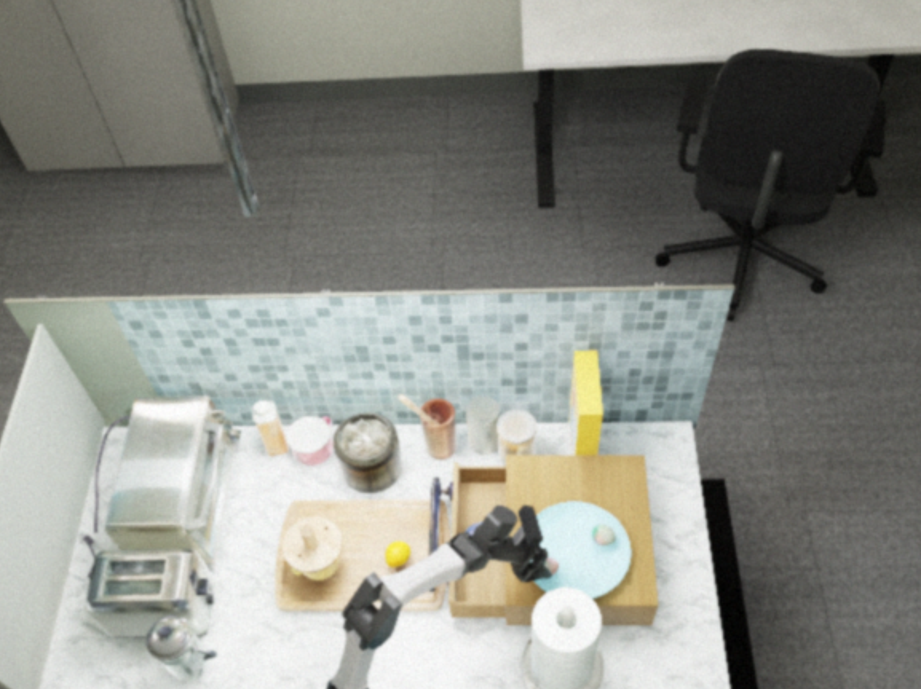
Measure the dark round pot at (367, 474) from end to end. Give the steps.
True span: about 20.8 cm
Endpoints: (360, 413), (376, 492)
Span in pixels = sqrt((376 - 360)^2 + (492 - 413)^2) = 81 px
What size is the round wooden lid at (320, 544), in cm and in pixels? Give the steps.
True span: about 14.4 cm
Endpoints: (282, 544), (343, 544)
Span in pixels = 343 - 282 = 61 px
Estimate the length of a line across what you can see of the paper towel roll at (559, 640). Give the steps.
True span: about 13.9 cm
Endpoints: (531, 640), (598, 640)
Span in pixels = 598 - 531 = 67 px
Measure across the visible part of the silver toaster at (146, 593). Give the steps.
True span: about 29.0 cm
Endpoints: (86, 593), (215, 593)
Span in pixels = 215 - 86 = 129 px
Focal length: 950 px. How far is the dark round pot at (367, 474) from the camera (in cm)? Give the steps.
Depth = focal length * true span / span in pixels = 950 * 20.8 / 81 = 244.0 cm
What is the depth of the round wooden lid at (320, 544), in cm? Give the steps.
Depth = focal length * true span / span in pixels = 950 * 14.4 / 61 = 224.3 cm
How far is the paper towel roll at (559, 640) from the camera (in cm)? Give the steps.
Depth = focal length * true span / span in pixels = 950 * 13.9 / 67 = 197.1 cm
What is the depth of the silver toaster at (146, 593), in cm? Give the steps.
Depth = focal length * true span / span in pixels = 950 * 29.0 / 129 = 213.6 cm
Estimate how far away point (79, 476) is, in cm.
247.3
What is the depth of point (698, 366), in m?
2.349
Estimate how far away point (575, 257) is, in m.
3.812
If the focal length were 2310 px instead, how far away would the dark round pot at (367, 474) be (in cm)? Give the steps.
Depth = focal length * true span / span in pixels = 2310 * 20.8 / 81 = 593.2 cm
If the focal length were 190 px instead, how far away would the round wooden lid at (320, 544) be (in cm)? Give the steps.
Depth = focal length * true span / span in pixels = 190 * 14.4 / 61 = 44.9 cm
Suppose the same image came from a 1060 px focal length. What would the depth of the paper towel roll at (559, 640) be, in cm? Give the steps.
Depth = focal length * true span / span in pixels = 1060 * 13.9 / 67 = 219.9 cm
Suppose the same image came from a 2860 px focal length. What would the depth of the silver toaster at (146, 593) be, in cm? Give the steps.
Depth = focal length * true span / span in pixels = 2860 * 29.0 / 129 = 642.9 cm
